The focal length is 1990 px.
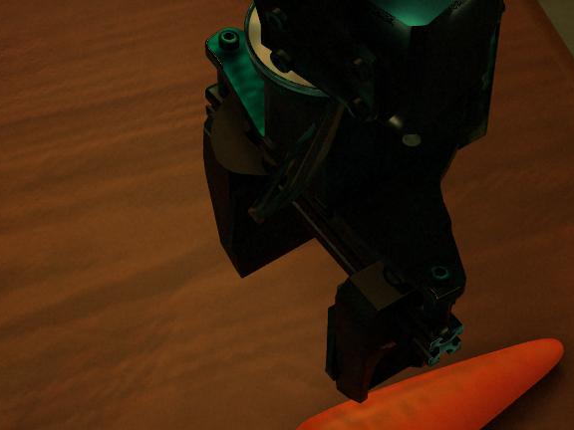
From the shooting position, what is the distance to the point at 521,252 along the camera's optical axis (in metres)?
0.625

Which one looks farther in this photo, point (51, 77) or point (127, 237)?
point (51, 77)

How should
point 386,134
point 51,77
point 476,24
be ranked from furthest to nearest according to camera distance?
point 51,77, point 386,134, point 476,24

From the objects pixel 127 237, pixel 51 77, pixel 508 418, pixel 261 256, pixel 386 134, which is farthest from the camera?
pixel 51 77

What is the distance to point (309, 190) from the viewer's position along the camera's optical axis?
1.555ft

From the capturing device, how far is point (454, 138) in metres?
0.483

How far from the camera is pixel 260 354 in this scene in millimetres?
601

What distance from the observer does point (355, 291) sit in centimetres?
47.3

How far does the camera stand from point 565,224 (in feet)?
2.075

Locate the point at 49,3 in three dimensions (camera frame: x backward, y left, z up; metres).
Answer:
(-0.692, 0.083, 0.074)

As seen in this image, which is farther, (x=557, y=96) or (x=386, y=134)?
(x=557, y=96)

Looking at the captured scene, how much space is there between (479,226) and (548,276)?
1.11 inches

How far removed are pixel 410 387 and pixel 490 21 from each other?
0.553ft

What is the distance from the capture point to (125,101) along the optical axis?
2.179 ft

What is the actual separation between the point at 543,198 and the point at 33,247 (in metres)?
0.163

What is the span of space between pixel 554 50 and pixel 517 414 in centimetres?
14.9

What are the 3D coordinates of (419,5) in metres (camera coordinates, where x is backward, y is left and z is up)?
(-0.404, -0.027, 0.042)

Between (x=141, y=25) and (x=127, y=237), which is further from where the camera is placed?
(x=141, y=25)

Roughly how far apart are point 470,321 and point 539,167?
0.066 metres

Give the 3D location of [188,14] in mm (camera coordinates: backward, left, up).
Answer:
(-689, 34, 69)

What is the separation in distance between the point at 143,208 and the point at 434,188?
0.180 metres

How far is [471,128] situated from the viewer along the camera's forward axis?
0.484 meters

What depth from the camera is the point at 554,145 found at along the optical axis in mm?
653
